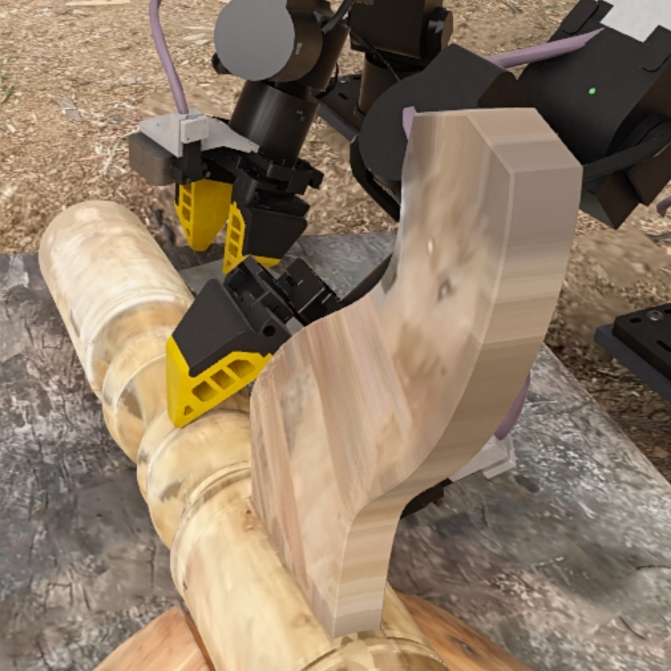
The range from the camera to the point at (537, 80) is 0.625 meters.
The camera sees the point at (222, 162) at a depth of 0.921 meters.
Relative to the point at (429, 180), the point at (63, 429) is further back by 0.454 meters.
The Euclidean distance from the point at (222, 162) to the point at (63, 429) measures 0.241 meters.
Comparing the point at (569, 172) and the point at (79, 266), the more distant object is the point at (79, 266).
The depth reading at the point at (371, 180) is 0.592 meters.
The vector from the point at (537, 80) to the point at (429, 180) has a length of 0.307 meters.
